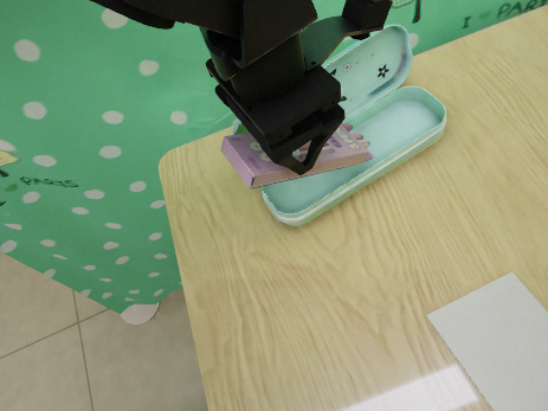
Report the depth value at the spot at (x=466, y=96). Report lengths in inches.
roughly 20.6 inches

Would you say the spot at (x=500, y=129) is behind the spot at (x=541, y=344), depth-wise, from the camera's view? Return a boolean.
true

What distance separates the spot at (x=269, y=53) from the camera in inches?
roughly 11.0 inches

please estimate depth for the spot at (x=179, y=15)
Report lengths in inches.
roughly 8.8 inches

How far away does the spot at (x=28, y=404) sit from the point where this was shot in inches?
roughly 45.8 inches

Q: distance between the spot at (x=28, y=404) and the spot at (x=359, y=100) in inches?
roughly 50.7 inches

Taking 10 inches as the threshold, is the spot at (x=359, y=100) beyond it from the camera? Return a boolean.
true

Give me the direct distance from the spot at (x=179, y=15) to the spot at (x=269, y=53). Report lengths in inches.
roughly 2.8 inches

